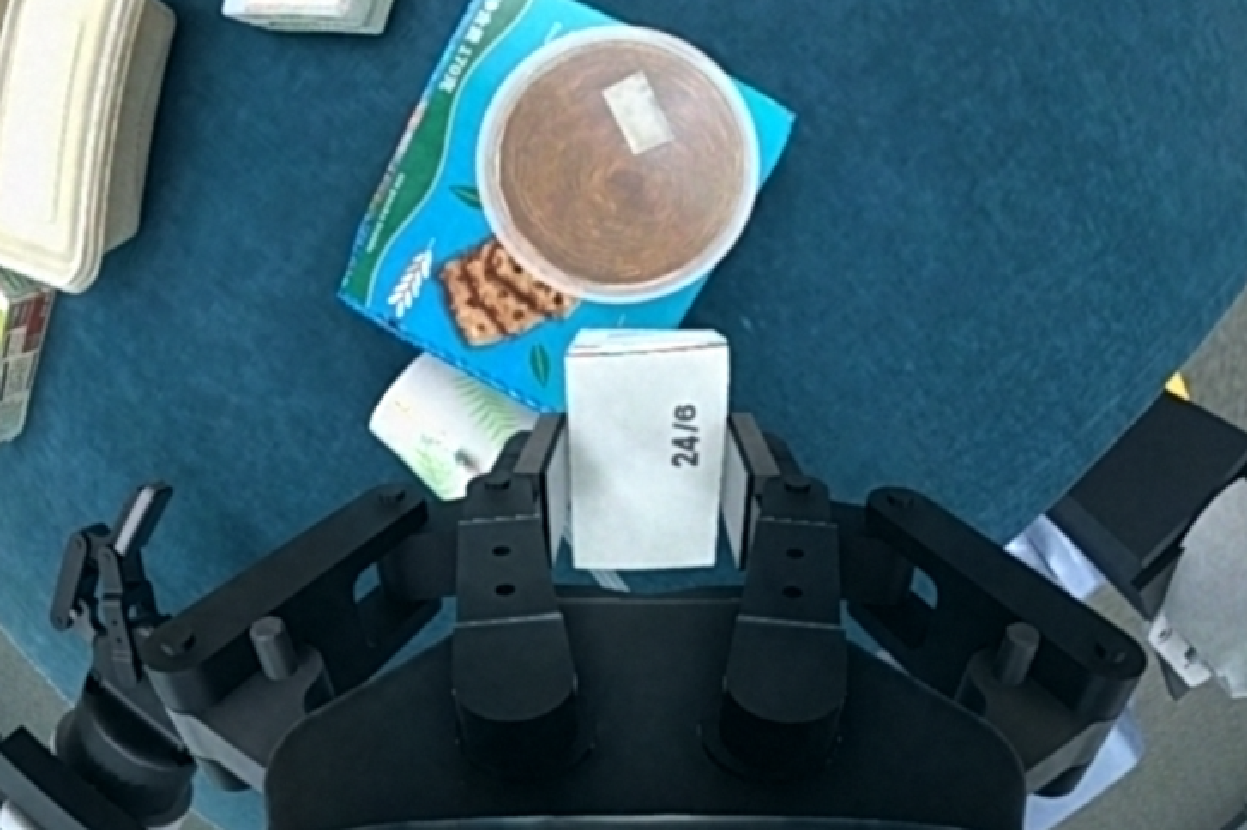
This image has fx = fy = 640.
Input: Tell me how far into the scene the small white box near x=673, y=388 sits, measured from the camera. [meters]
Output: approx. 0.14 meters
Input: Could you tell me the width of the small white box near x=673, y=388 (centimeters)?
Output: approx. 4 centimeters
